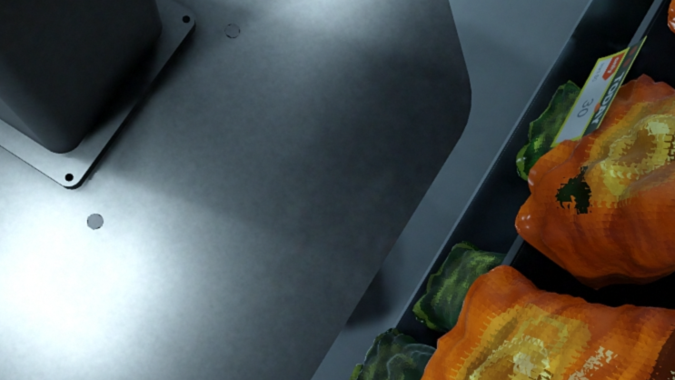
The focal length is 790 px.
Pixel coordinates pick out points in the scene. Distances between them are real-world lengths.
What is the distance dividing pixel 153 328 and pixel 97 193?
117 millimetres

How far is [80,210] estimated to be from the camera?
2.059 feet

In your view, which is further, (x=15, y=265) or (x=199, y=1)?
(x=199, y=1)

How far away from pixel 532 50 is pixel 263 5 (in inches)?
23.00

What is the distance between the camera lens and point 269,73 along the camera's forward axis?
668 millimetres

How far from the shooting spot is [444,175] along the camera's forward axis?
1096 millimetres

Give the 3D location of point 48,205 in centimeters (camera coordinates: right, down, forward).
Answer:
(-22.8, 1.2, 62.6)

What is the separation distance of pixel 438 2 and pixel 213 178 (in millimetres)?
251

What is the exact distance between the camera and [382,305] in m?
1.049

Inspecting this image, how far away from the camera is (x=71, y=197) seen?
0.629 meters

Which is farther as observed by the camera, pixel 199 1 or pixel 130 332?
pixel 199 1

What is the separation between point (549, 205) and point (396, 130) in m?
0.152

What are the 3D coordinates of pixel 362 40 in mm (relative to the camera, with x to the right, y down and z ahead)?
(22, -128, 683)

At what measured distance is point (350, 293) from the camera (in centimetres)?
63.5

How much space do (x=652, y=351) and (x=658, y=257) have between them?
6.9 centimetres

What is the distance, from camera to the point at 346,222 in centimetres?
64.8

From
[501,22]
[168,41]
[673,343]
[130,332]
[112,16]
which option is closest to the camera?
[673,343]

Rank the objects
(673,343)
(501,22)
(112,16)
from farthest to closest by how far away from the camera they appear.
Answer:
1. (501,22)
2. (112,16)
3. (673,343)

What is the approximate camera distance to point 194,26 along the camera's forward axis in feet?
2.179

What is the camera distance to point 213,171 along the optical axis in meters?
0.645

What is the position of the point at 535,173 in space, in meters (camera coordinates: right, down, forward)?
(0.150, -0.013, 0.599)

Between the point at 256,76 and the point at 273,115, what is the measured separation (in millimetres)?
36

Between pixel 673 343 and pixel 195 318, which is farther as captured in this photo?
pixel 195 318
